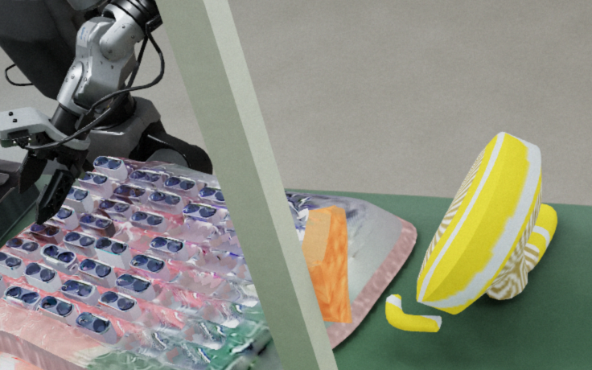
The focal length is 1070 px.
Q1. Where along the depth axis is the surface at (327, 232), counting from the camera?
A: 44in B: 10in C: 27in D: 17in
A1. A

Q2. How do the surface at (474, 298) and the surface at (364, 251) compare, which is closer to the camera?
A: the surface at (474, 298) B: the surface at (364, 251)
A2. A

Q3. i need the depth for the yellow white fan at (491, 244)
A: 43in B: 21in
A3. A

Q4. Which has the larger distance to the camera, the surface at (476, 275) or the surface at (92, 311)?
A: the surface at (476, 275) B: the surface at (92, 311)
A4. B

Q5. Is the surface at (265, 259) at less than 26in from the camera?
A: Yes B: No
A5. B

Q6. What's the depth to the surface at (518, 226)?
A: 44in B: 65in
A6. A

